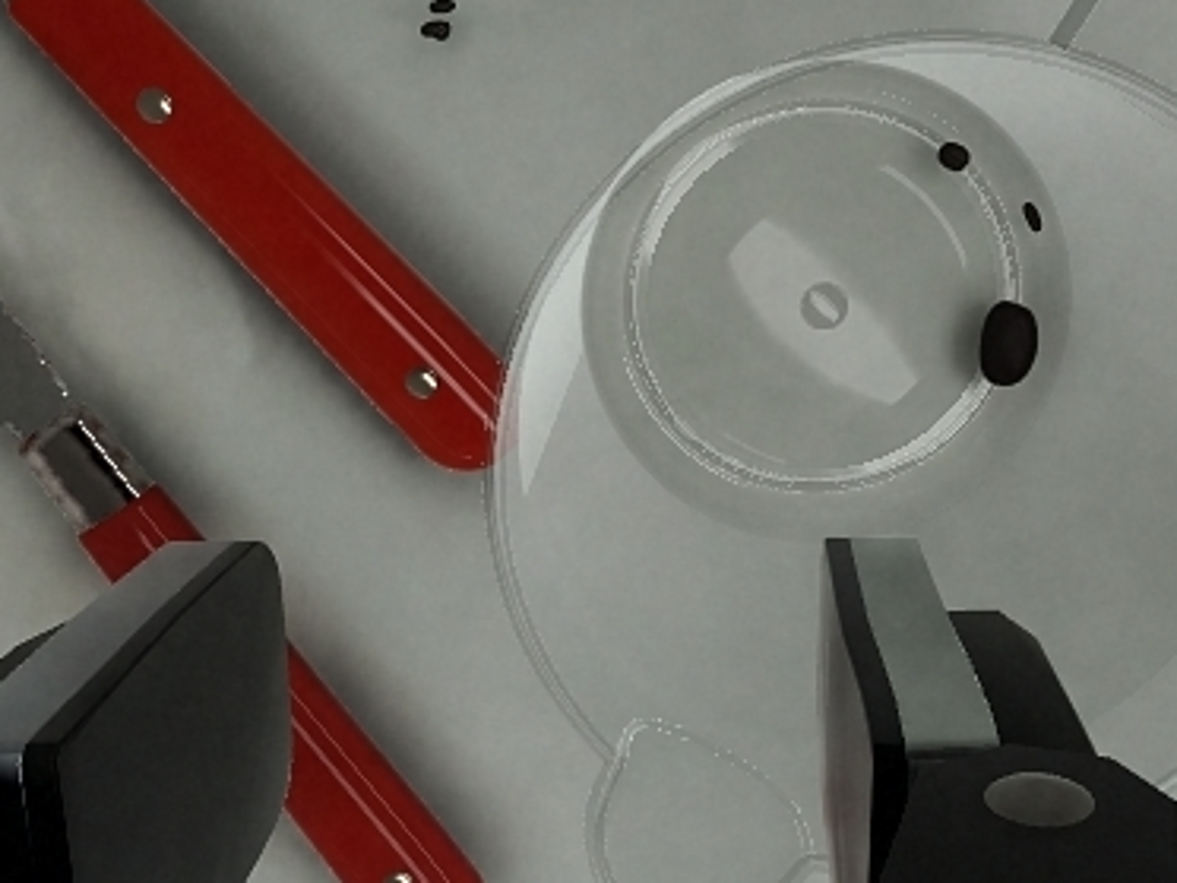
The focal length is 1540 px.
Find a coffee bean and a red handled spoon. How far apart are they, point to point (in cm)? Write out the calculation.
Coffee bean: pixel (1004, 362), depth ≈ 22.1 cm
Red handled spoon: pixel (406, 318), depth ≈ 21.1 cm
Difference across the image ≈ 8.4 cm
Depth difference = 22.1 − 21.1 = 1.0 cm
Straight-line distance = √(difference across the image² + depth difference²) = √(8.4² + 1.0²) = 8.5 cm
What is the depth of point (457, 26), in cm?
21.0
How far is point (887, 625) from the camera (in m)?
0.093
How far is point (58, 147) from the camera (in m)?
0.212
